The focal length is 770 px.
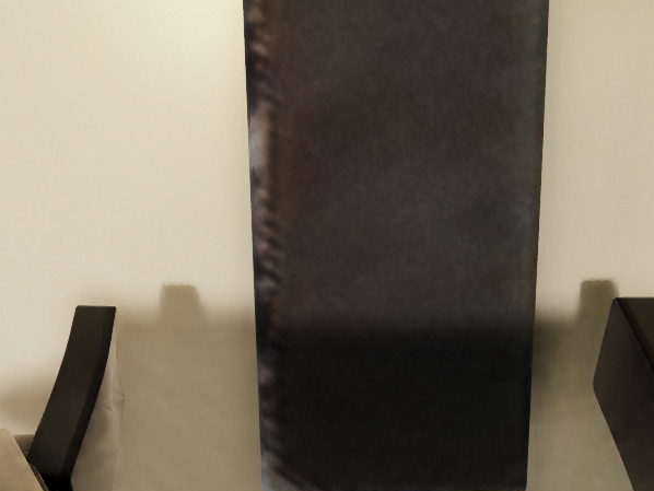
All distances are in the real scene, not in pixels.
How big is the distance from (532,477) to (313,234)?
0.272 feet

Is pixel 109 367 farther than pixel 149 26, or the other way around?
pixel 149 26

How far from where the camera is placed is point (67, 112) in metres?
0.157

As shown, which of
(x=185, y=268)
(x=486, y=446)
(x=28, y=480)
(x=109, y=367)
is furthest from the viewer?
(x=185, y=268)

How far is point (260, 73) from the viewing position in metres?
0.127

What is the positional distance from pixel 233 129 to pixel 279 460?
0.066 meters

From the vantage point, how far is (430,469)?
142 millimetres

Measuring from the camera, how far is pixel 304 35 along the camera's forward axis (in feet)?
0.413

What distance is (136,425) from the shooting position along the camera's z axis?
0.562ft

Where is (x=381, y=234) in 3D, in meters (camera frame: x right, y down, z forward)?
(0.009, -0.002, 0.133)

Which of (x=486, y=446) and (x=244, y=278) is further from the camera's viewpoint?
(x=244, y=278)

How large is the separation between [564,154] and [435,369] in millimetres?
54

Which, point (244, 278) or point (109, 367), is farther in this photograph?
point (244, 278)

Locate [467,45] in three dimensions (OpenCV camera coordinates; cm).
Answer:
(2.3, -3.3, 12.6)

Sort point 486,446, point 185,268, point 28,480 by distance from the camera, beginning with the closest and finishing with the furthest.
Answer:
point 28,480, point 486,446, point 185,268

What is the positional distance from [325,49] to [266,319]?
0.047 meters

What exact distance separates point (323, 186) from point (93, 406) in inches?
2.02

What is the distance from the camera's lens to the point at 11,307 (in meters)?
0.166

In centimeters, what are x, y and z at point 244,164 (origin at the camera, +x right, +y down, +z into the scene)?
(-1.7, -1.7, 15.9)

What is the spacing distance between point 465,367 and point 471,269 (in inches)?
0.71

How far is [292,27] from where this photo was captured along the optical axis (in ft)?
0.412

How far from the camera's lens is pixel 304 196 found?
132mm

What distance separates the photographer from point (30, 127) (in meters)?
0.157
